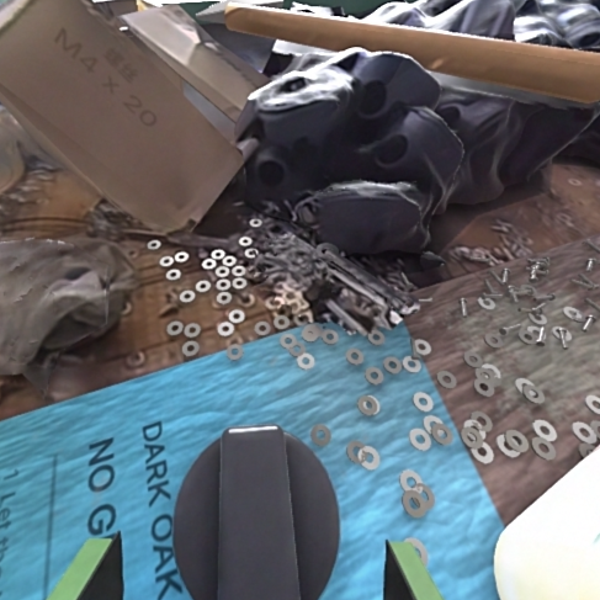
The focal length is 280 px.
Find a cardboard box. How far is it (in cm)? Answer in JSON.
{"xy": [153, 136], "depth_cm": 20.7}
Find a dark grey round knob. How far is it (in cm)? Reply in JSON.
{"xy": [239, 516], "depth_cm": 8.9}
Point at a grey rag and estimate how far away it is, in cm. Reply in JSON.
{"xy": [56, 283], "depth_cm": 15.2}
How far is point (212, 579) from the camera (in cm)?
8.9
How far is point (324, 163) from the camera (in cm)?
21.0
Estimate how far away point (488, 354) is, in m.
0.15
